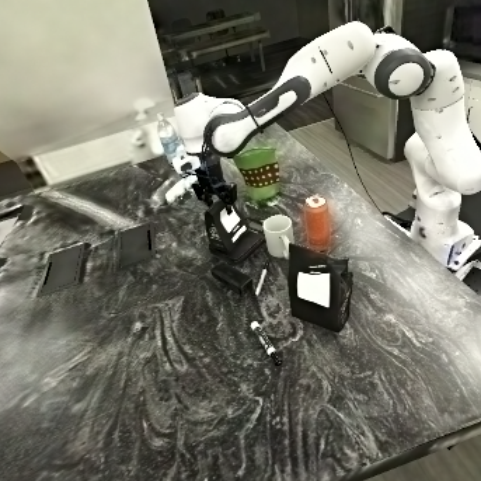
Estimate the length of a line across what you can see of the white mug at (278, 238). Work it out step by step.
Physical size ≈ 12.3 cm
Edge pixels: (276, 216), (281, 257)
Size in pixels = √((281 - 276)² + (257 - 216)²) = 41 px
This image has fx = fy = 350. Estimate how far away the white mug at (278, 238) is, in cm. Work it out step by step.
Depth = focal length · physical size / size in pixels = 350 · 12.3 / 41 = 105.0 cm
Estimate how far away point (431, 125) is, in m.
0.843
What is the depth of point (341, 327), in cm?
79.0
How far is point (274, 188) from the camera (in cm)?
128.7
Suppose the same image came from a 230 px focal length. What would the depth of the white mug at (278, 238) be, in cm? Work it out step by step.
Depth = focal length · physical size / size in pixels = 230 · 12.3 / 41 = 69.0 cm
